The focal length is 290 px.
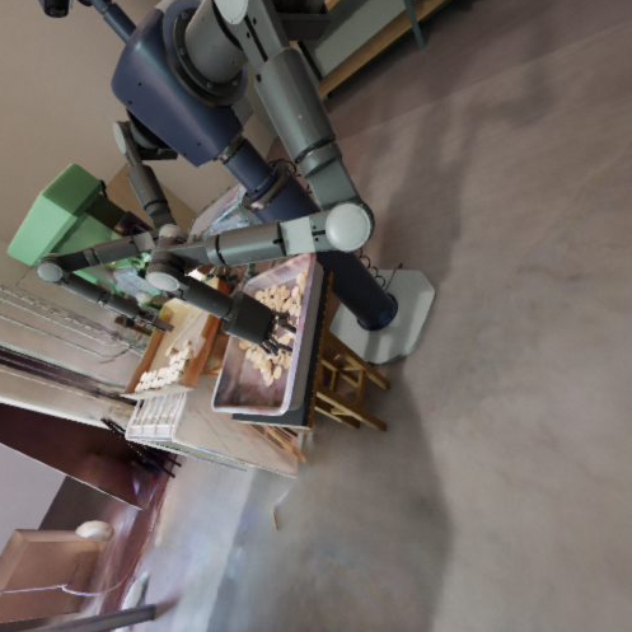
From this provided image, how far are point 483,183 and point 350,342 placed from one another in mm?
1039

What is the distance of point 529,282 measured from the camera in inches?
42.23

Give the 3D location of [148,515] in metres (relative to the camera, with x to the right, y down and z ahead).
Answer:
(-0.947, 1.133, 1.654)

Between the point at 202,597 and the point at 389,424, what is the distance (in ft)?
3.530

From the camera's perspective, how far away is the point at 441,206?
1.554 m

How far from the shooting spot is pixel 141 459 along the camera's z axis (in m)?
1.700

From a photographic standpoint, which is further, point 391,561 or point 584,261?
point 584,261

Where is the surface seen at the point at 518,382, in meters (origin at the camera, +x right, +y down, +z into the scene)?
(0.653, 0.214, 0.932)

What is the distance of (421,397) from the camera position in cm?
109.5

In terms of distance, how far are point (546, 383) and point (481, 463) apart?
316 millimetres

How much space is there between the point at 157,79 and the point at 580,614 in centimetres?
146.8

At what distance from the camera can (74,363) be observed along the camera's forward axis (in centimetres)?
127.1

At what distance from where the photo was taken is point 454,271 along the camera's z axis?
1296 millimetres

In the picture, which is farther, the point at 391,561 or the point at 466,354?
the point at 466,354

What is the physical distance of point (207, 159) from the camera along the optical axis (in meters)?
0.774

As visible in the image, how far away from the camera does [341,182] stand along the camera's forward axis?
19.01 inches

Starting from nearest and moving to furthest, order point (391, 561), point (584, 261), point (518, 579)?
point (518, 579)
point (391, 561)
point (584, 261)

